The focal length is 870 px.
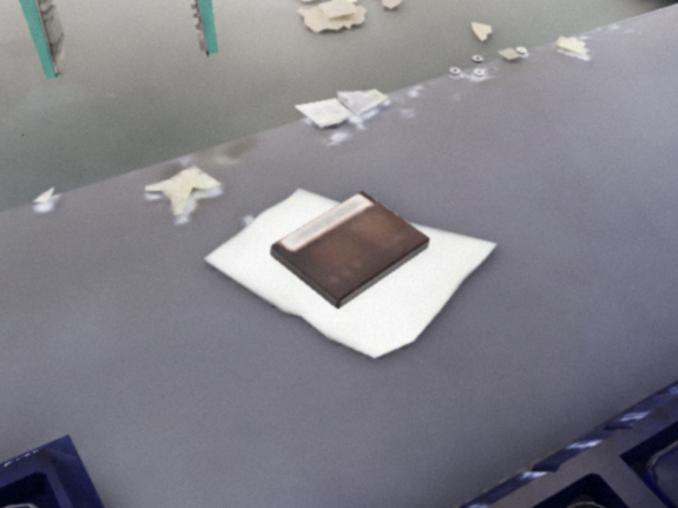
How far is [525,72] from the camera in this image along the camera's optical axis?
468mm

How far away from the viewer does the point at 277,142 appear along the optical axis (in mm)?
409

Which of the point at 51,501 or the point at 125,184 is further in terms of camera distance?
the point at 125,184

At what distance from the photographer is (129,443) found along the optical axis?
287 mm

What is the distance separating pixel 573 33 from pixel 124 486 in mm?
411

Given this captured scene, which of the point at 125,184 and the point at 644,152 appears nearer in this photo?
the point at 125,184

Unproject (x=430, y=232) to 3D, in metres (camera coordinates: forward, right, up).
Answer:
(0.370, 0.039, 0.009)

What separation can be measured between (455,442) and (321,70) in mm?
270

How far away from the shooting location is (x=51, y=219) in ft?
1.181

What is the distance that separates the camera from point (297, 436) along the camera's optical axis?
0.967 ft

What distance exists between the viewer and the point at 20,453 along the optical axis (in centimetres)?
28.1

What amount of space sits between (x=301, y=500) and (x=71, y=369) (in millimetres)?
96

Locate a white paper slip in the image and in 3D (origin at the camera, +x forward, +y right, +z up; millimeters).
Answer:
[401, 295], at (342, 25, -16)

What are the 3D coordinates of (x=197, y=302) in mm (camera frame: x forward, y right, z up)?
(334, -55, -19)

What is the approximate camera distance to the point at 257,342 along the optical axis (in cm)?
32.3

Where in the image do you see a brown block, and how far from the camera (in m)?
[354,243], 0.352 m

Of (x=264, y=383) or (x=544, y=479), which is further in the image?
(x=264, y=383)

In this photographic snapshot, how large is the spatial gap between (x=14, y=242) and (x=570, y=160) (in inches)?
9.97

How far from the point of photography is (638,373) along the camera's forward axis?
32.7 cm
